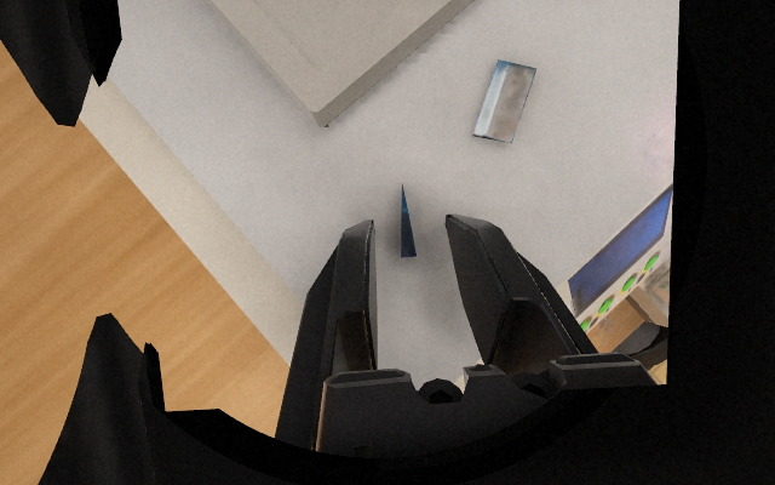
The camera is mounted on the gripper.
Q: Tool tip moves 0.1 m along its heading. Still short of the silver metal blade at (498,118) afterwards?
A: no
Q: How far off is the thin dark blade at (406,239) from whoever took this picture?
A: Estimated at 0.128 m.
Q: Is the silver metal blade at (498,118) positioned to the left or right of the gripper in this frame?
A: Right, judging by the image.
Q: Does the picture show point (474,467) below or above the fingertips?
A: In the picture, point (474,467) is below the fingertips.
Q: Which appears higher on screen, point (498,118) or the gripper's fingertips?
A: In the image, point (498,118) appears higher than the gripper's fingertips.
